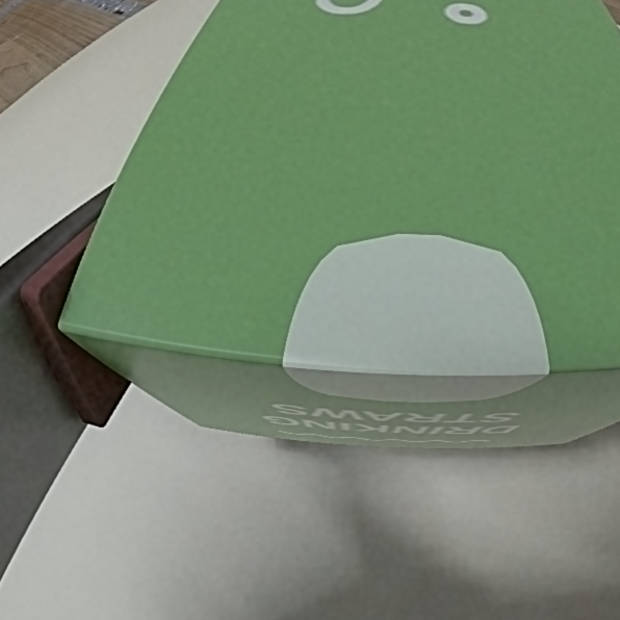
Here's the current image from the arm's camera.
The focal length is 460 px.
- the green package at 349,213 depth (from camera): 0.046 metres.
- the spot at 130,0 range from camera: 0.257 metres.
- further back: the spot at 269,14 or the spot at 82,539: The spot at 82,539.
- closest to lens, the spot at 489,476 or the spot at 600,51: The spot at 600,51.
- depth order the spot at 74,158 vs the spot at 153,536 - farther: The spot at 74,158.
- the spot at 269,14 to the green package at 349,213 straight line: 0.045 metres.
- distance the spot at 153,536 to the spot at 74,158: 0.144 metres.
